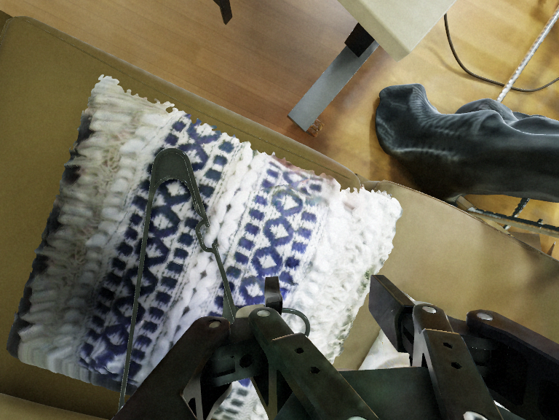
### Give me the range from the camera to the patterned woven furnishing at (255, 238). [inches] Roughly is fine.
15in

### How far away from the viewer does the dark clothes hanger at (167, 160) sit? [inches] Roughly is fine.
14in

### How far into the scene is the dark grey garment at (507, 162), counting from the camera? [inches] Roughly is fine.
22in

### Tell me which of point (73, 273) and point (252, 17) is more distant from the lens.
point (252, 17)

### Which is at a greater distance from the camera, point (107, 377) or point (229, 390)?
point (107, 377)

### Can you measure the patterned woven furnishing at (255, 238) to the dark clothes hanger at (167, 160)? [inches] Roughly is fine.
6in

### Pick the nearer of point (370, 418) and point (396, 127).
point (370, 418)

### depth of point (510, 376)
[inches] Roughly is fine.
4in

